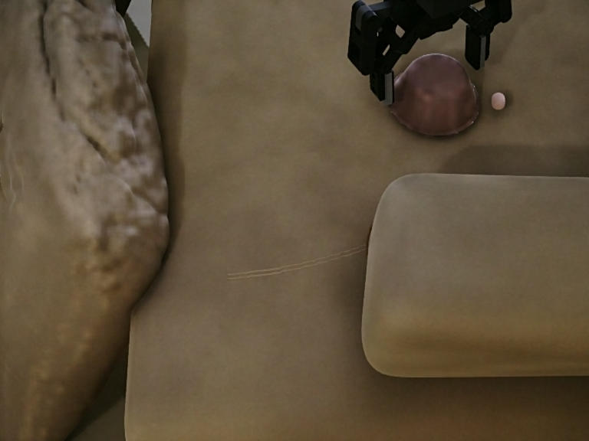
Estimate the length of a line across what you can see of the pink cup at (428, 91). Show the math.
Physical size ~ 7.5 cm
Endpoints: (407, 67), (463, 130)
Size in pixels = sqrt((463 - 407)**2 + (130 - 67)**2) = 84 px
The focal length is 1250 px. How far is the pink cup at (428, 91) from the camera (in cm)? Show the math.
Distance from the camera = focal length * physical size / size in pixels = 1250 * 7.5 / 84 = 111.6 cm
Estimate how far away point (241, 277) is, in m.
1.035
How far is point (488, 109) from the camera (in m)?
1.125
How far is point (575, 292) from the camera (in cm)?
83.1
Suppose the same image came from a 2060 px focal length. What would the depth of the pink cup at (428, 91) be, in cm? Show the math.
Distance from the camera = focal length * physical size / size in pixels = 2060 * 7.5 / 84 = 183.9 cm
